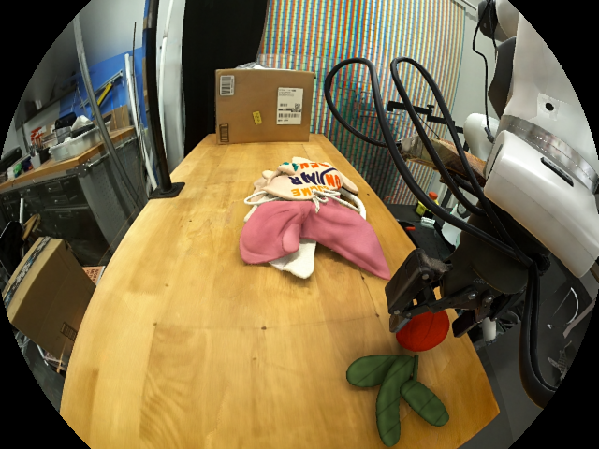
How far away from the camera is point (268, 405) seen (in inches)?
6.28

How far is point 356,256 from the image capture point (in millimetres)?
319

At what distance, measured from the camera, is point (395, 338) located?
229 millimetres

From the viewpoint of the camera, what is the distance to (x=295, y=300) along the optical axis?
0.892 feet

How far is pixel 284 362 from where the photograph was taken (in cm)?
20.2

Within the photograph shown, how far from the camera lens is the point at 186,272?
0.29 metres

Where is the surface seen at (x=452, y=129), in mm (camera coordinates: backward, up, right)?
(-113, 68, 110)

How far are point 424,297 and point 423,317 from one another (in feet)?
0.18

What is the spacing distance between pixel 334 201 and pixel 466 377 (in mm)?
355

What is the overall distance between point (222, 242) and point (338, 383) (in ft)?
0.92

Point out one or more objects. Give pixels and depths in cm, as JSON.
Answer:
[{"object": "pink cloth", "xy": [278, 221], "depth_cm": 31.2}, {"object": "white cloth", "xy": [299, 268], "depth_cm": 28.6}, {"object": "thin white cord", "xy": [332, 193], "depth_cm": 36.8}, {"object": "plush radish toy", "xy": [422, 403], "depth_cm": 14.2}, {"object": "cardboard box", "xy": [269, 98], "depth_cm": 71.6}, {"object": "cream cloth", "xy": [293, 174], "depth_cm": 41.5}]

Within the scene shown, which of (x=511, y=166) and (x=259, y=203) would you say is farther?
(x=259, y=203)

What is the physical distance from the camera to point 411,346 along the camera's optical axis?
0.19 meters

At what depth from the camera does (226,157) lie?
0.67 m

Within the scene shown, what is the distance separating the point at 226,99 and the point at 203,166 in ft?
0.98

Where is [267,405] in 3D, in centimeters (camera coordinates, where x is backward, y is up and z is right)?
(-15.9, -18.7, -3.3)

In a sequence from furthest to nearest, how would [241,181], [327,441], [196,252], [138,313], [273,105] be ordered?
[273,105] > [241,181] > [196,252] > [138,313] > [327,441]

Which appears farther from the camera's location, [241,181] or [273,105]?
[273,105]
